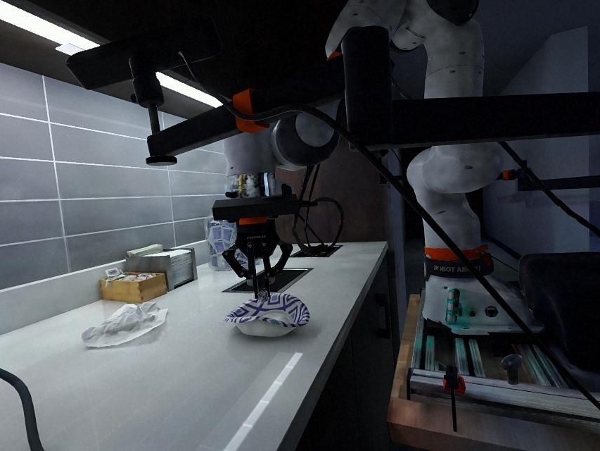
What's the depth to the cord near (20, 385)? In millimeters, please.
~340 mm.
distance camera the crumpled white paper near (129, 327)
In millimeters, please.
~614 mm.
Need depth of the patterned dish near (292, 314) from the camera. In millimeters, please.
~594 mm.
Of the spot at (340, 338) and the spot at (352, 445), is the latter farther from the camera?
Yes.
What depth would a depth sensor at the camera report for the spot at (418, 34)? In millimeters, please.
~621 mm.
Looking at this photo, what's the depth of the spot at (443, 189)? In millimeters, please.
~633 mm.
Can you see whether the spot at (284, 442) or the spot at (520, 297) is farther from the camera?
The spot at (520, 297).
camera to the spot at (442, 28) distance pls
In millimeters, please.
~594 mm.
